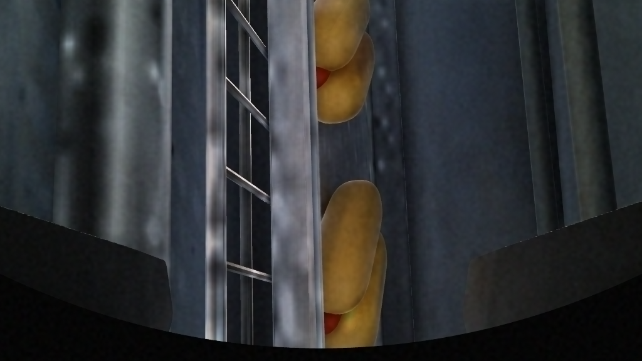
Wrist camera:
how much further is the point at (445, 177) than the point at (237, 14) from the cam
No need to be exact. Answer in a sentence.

The point at (445, 177) is farther from the camera than the point at (237, 14) by 22cm.

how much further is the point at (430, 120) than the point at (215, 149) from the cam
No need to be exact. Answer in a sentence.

The point at (430, 120) is farther from the camera than the point at (215, 149) by 25cm.

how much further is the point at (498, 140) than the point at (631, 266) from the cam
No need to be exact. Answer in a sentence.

The point at (498, 140) is farther from the camera than the point at (631, 266) by 32cm.

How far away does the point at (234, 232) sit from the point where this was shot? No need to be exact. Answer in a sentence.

The point at (234, 232) is at a depth of 31cm.

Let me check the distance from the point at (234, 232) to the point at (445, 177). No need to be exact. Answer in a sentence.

Between the point at (234, 232) and the point at (445, 177), the distance is 13cm.

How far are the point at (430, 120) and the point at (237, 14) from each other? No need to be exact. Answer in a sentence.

A string stretched from the point at (430, 120) to the point at (237, 14) would measure 24cm.

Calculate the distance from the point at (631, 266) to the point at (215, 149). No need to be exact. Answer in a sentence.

distance from the point at (631, 266) to the point at (215, 149) is roughly 9cm

